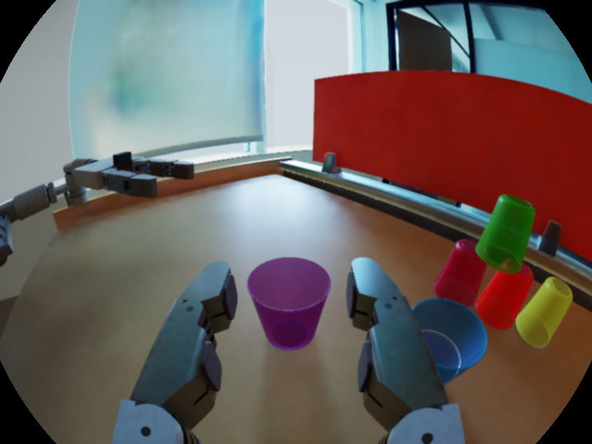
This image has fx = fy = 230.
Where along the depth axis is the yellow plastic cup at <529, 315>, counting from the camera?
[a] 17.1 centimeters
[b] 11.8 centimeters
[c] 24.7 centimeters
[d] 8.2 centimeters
[a] 17.1 centimeters
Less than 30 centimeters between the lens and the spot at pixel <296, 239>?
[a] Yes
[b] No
[b] No
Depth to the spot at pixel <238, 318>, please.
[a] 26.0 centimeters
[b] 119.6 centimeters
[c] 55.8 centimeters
[a] 26.0 centimeters
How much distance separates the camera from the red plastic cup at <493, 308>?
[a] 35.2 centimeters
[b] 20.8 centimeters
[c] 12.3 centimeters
[b] 20.8 centimeters
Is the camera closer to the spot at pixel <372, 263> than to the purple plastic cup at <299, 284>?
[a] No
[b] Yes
[b] Yes
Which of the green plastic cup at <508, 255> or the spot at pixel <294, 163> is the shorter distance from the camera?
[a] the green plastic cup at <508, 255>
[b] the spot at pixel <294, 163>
[a] the green plastic cup at <508, 255>
